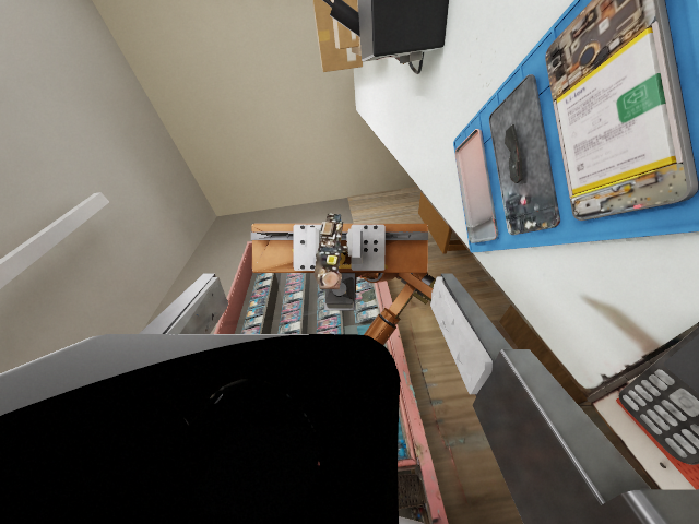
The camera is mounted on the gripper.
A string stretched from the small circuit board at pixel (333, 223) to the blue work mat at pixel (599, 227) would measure 0.234 m.
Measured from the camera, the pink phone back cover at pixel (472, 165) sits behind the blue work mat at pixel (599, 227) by 0.163 m.
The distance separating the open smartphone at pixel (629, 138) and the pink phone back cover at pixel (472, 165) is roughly 0.208 m.
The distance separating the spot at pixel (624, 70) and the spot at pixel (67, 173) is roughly 2.031 m.
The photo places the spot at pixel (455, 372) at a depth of 1.124 m.
